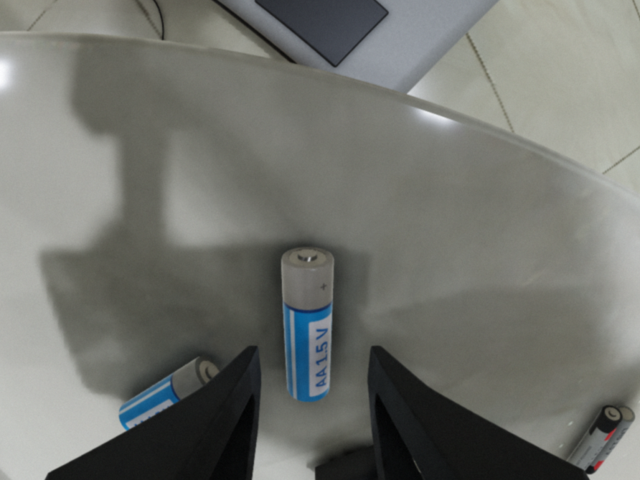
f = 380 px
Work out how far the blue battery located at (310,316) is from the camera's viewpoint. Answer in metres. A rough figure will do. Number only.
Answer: 0.10
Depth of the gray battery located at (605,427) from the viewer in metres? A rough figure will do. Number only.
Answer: 0.14
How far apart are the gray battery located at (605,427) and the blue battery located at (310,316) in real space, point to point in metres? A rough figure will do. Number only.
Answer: 0.17
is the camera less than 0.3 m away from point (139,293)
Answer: Yes.
